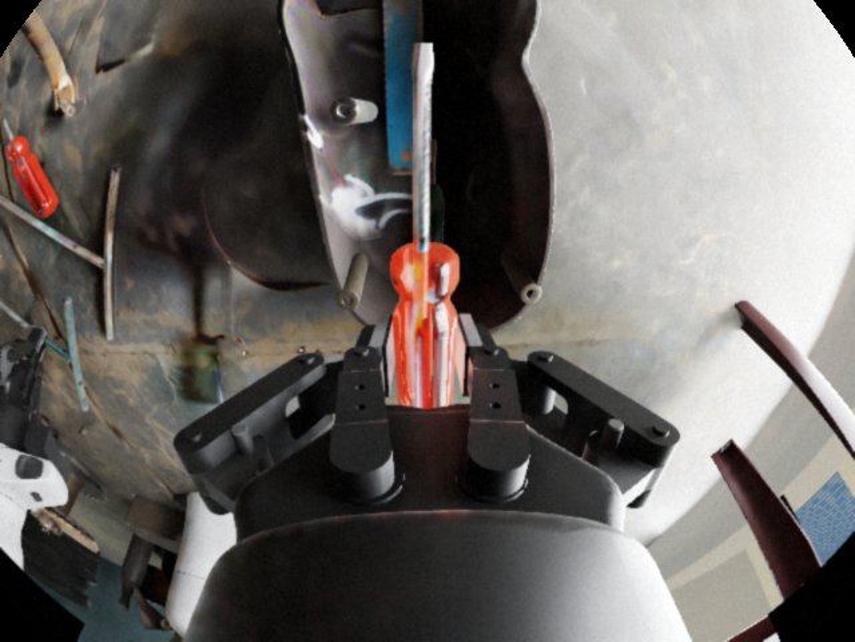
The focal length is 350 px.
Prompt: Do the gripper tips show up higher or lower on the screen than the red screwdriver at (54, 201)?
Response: Lower.

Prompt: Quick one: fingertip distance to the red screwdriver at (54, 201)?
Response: Approx. 0.363 m.

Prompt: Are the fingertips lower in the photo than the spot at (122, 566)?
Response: No.

